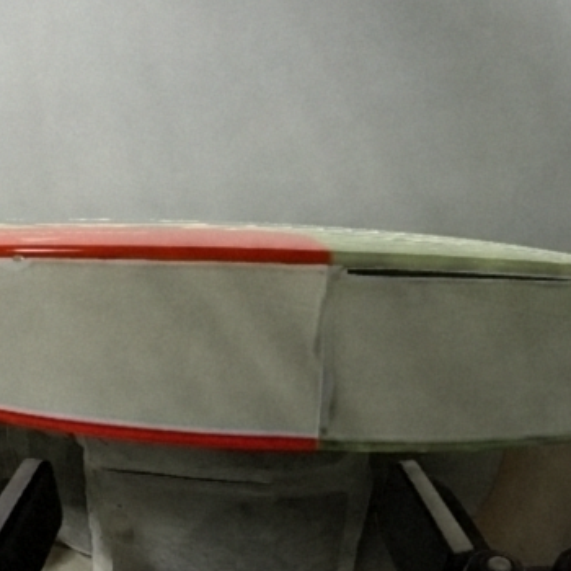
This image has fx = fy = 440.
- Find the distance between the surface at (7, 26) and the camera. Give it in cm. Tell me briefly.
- Its depth is about 13.8 cm.
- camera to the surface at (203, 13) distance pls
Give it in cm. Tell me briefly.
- The camera is 14.6 cm from the surface at (203, 13).
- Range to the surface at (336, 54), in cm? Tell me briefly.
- Approximately 15.4 cm.
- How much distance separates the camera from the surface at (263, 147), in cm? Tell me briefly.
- About 15.8 cm.
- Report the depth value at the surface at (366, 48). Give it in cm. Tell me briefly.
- Looks like 15.4 cm.
